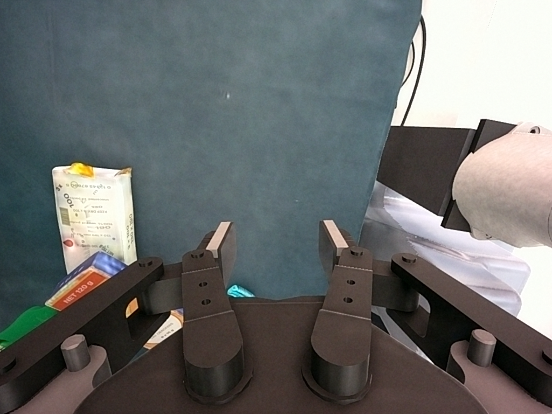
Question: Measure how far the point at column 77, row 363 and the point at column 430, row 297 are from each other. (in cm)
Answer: approx. 10.1 cm

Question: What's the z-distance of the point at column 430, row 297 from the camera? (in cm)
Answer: approx. 8.7 cm

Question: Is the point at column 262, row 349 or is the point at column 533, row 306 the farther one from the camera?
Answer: the point at column 533, row 306

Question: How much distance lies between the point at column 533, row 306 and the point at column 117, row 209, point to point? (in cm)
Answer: approx. 187.6 cm

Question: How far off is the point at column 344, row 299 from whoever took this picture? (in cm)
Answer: approx. 7.6 cm

